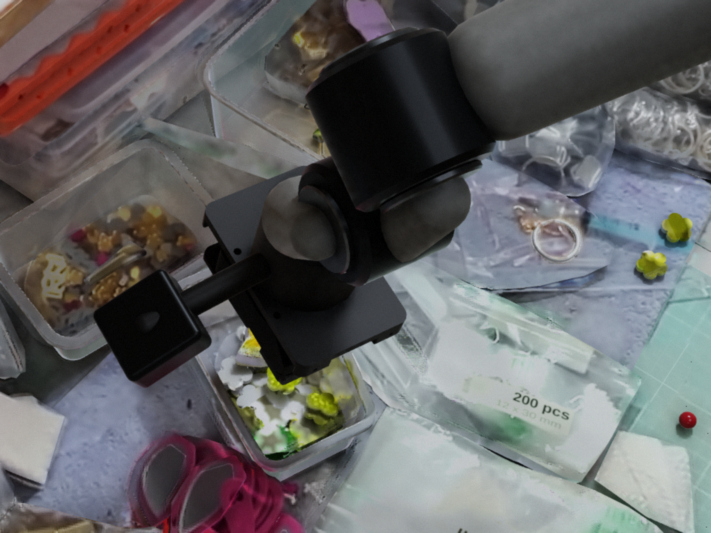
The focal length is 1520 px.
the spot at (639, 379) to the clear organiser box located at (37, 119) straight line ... 15.5 inches.
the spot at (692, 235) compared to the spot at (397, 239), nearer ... The spot at (397, 239).
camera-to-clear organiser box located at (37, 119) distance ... 34.6 inches.
